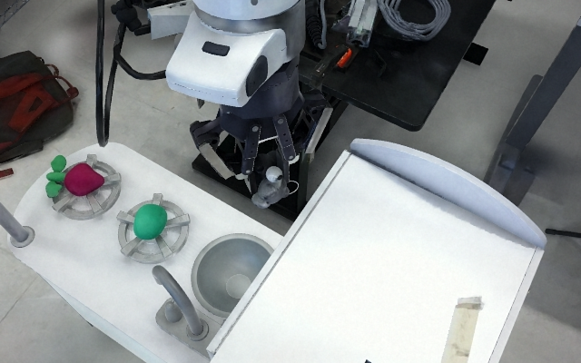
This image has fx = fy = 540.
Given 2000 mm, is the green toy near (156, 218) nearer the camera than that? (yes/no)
Yes.
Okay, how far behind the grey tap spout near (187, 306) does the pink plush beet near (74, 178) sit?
206 mm.
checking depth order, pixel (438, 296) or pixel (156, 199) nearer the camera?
Pixel (438, 296).
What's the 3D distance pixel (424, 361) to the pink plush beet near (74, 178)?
745 mm.
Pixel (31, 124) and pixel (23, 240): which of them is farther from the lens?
Pixel (31, 124).
